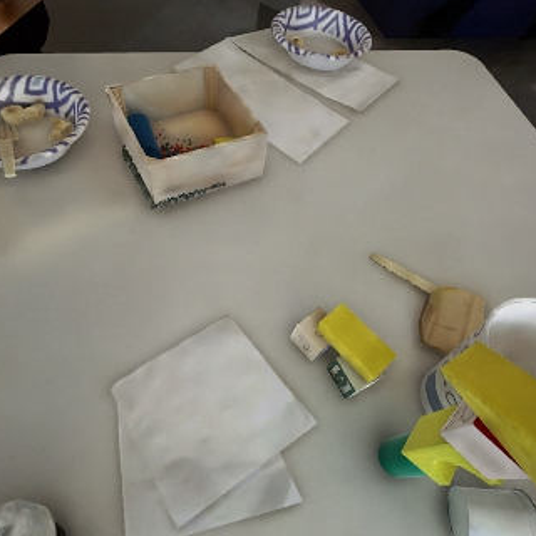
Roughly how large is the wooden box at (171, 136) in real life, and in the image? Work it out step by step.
Physical span ≈ 16.2 cm
Edge pixels: (122, 149), (255, 115)
Apparent span = √((255 - 122)² + (149 - 115)²) = 137 px
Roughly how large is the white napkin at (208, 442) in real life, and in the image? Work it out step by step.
Physical span ≈ 14.2 cm
Edge pixels: (179, 342), (232, 522)
Apparent span = √((232 - 179)² + (522 - 342)²) = 188 px
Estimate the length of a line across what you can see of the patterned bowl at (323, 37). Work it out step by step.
Physical span ≈ 15.0 cm
Edge pixels: (275, 37), (371, 37)
Apparent span = 371 - 275 = 96 px
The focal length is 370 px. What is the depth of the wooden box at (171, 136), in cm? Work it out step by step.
Depth = focal length × physical span / apparent span = 370 × 16.2 / 137 = 43.8 cm
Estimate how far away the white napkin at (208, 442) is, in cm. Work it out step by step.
Depth = focal length × physical span / apparent span = 370 × 14.2 / 188 = 27.9 cm
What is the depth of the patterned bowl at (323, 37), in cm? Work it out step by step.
Depth = focal length × physical span / apparent span = 370 × 15.0 / 96 = 57.8 cm
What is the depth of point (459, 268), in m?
0.396
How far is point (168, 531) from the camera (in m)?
0.256
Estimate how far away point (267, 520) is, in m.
0.266
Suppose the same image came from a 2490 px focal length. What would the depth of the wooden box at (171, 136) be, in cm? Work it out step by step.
Depth = focal length × physical span / apparent span = 2490 × 16.2 / 137 = 294.4 cm
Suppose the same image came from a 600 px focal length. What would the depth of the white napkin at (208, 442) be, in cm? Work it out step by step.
Depth = focal length × physical span / apparent span = 600 × 14.2 / 188 = 45.3 cm
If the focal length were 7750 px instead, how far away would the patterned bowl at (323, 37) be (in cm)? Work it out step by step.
Depth = focal length × physical span / apparent span = 7750 × 15.0 / 96 = 1210.9 cm
